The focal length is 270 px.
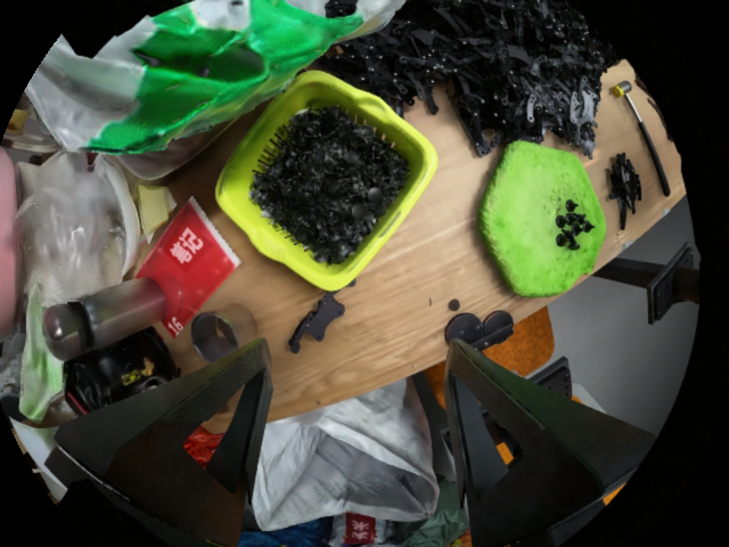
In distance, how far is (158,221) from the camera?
0.297 metres

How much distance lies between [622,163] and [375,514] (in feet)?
2.243

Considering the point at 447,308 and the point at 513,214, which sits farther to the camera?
the point at 447,308

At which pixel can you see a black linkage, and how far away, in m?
[326, 313], 0.287 m

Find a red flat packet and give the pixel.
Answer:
[181,246]

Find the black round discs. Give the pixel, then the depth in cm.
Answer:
[475,333], 29.9 cm

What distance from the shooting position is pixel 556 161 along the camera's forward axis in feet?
0.795

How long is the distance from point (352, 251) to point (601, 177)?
15.24 inches

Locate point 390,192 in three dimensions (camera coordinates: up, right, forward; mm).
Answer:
(81, 26, 257)

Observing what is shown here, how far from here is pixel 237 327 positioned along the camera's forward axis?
0.267 m

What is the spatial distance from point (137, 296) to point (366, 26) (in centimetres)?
38.5

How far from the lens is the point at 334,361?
12.45 inches

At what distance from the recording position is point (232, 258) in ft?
0.983

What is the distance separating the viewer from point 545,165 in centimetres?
24.4

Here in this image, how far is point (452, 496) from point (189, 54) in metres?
1.446

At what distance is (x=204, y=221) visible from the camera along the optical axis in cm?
29.4

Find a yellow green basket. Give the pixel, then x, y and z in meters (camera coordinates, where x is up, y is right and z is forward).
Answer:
(314, 90), at (0.193, -0.052, 0.232)

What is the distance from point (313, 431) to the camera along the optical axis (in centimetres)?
56.2

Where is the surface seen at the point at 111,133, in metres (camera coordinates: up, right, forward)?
(0.078, -0.142, 0.085)

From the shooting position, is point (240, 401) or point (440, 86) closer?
point (240, 401)

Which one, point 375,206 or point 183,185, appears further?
point 183,185
